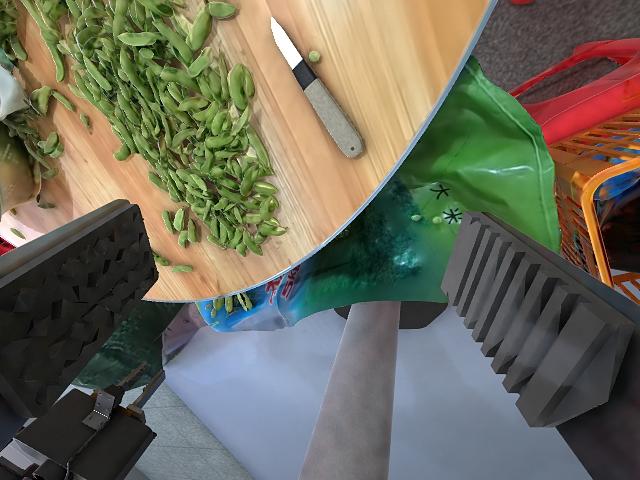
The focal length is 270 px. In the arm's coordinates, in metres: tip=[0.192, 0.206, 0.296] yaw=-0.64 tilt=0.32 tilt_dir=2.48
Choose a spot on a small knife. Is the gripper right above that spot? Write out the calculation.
Small knife: at (335, 125)
Spot straight below the gripper: (387, 138)
Offset right in the image: about -0.052 m
Offset up in the image: about 0.009 m
Image right, in the arm's axes = (cos(yaw), sin(yaw)) = (cos(-0.64), sin(-0.64)) = (0.802, -0.597)
Image up, in the arm's axes = (-sin(yaw), cos(yaw)) = (0.597, 0.802)
Move = offset right * image right + offset up * image up = -0.052 * (0.802, -0.597) + 0.009 * (0.597, 0.802) = (-0.036, 0.038) m
New position = tip + move = (0.192, 0.206) + (-0.036, 0.038) = (0.156, 0.244) m
Length of the move = sqrt((-0.036)^2 + 0.038^2) = 0.052 m
Lined up (within 0.02 m)? 0.052 >= 0.02, so no
